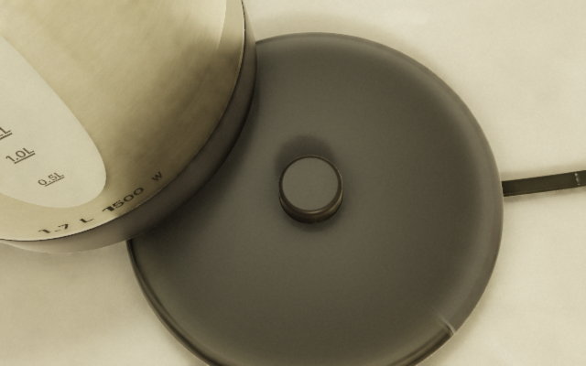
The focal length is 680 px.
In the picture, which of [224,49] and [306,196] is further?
[306,196]

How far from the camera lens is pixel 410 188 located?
283 millimetres

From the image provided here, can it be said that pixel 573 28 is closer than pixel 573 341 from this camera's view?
No

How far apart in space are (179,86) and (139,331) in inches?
4.56

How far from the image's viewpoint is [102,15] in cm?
18.9

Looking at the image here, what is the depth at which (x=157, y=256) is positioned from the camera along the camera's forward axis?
10.95 inches

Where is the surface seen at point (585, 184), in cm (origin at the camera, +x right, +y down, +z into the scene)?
(12.7, 0.1, 29.5)

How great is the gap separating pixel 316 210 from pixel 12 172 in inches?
4.51

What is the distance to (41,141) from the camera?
0.200 meters

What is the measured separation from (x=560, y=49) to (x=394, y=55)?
0.276 feet

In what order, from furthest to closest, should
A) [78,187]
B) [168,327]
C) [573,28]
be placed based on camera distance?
[573,28] → [168,327] → [78,187]

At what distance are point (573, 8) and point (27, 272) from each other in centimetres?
28.4

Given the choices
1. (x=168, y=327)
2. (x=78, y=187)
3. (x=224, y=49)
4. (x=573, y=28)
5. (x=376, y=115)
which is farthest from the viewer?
(x=573, y=28)

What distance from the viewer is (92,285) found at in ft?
0.966

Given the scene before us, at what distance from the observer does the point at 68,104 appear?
197mm

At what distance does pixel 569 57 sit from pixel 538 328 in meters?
0.130

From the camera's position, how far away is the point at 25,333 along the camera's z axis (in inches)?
11.37

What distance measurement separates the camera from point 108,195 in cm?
23.8

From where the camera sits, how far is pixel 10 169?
8.08 inches

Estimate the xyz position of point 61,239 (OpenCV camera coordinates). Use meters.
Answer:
(-0.088, 0.021, 0.258)

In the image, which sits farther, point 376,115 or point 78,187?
point 376,115

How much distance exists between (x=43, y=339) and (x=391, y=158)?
0.166 m

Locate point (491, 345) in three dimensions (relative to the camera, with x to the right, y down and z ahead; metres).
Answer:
(0.081, 0.067, 0.279)
